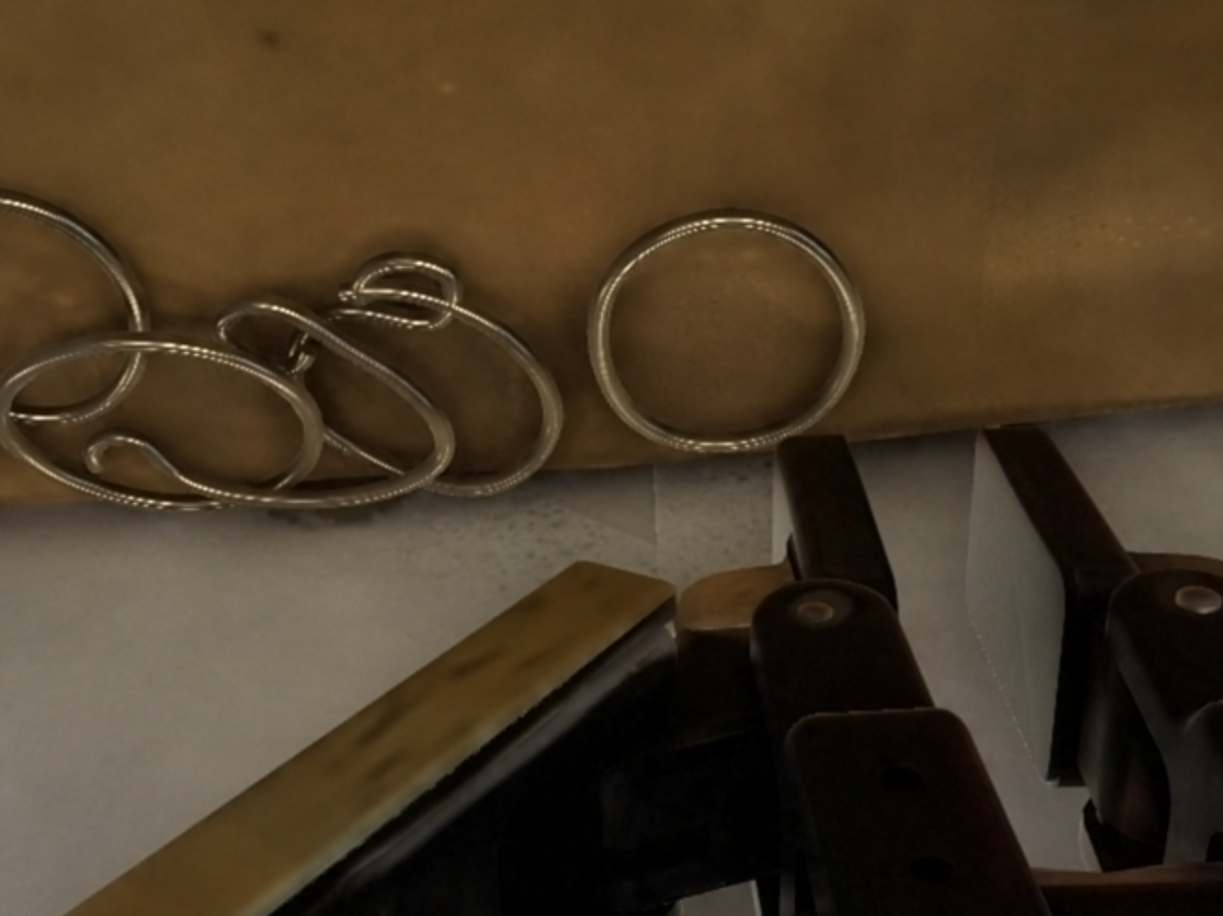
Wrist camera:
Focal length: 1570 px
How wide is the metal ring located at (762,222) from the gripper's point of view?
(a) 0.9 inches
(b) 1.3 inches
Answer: (b)
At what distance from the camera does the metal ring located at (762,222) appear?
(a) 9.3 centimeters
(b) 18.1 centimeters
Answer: (b)
